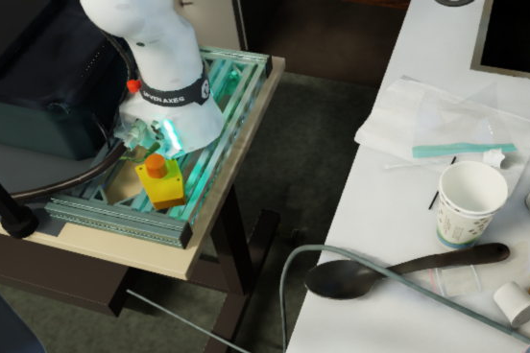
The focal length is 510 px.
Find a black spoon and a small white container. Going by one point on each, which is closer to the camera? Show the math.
Black spoon: pixel (325, 274), depth ≈ 74.7 cm
Small white container: pixel (520, 311), depth ≈ 66.8 cm
Compare the depths: 66.8 < 74.7
Closer: small white container
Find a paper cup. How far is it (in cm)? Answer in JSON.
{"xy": [471, 193], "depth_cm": 75.2}
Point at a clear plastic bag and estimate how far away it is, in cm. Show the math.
Location: (441, 119)
Edge pixels: (414, 130), (500, 116)
Span in pixels = √((500 - 414)² + (130 - 116)²) = 87 px
True span ≈ 14.3 cm
Depth = focal length · true span / span in pixels = 510 · 14.3 / 87 = 83.8 cm
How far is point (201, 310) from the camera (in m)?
1.701
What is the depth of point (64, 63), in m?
0.938
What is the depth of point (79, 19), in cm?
100.9
